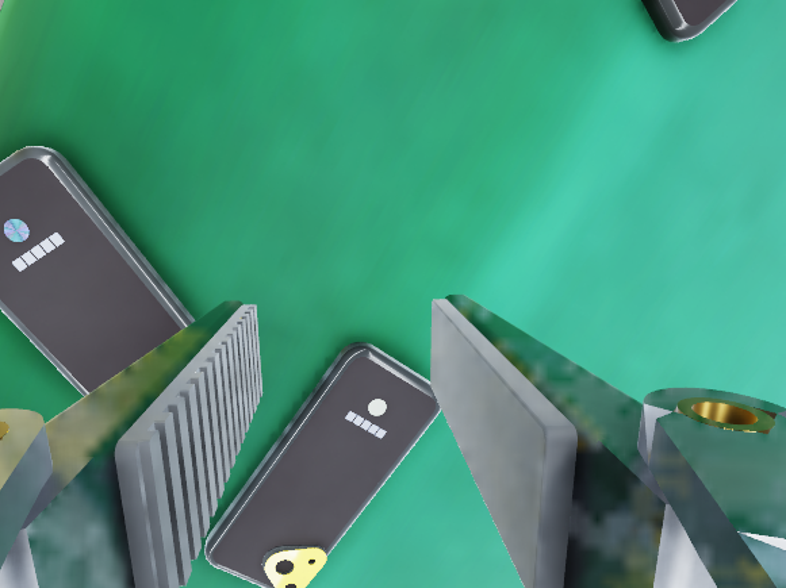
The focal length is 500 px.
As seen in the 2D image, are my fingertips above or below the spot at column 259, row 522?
above
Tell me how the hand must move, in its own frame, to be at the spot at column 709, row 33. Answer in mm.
130 mm to the right, 88 mm up, 90 mm forward
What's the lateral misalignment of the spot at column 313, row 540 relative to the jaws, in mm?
13 mm to the left
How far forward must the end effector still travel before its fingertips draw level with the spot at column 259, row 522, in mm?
72 mm
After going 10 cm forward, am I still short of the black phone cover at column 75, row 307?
nope
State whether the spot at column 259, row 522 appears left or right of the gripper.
left
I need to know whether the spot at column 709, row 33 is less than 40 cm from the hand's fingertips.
yep
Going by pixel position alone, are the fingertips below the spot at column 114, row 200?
yep
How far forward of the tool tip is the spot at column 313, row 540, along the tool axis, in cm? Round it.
7 cm
